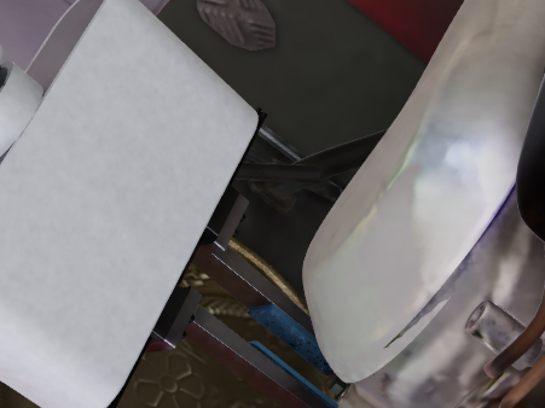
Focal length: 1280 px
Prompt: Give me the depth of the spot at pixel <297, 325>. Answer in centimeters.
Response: 56.2 cm.

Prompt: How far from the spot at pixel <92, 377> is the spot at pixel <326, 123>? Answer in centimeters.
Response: 60.0 cm.

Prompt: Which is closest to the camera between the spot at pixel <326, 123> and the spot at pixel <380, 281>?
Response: The spot at pixel <380, 281>.

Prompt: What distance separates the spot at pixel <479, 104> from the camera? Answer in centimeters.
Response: 52.6 cm.

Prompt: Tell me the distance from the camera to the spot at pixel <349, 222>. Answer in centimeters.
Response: 51.9 cm.

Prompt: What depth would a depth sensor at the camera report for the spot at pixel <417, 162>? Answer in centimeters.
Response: 50.3 cm.

